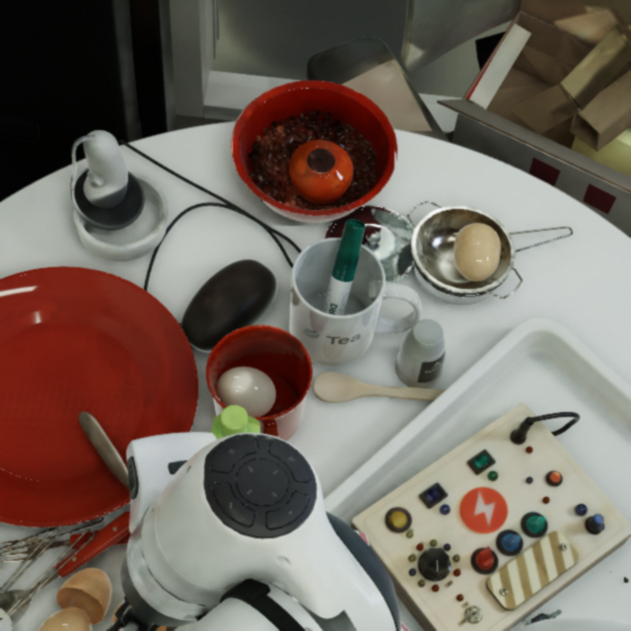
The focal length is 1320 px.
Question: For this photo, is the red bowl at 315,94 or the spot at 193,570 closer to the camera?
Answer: the spot at 193,570

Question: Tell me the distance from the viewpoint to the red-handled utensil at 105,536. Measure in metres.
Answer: 1.1 meters

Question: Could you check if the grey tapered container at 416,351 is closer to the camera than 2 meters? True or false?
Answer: true

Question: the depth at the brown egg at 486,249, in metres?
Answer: 1.2 meters

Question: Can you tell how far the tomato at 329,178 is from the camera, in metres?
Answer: 1.3 meters

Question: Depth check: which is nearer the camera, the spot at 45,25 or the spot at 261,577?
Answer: the spot at 261,577

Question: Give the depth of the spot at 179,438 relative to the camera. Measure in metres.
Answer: 0.9 meters

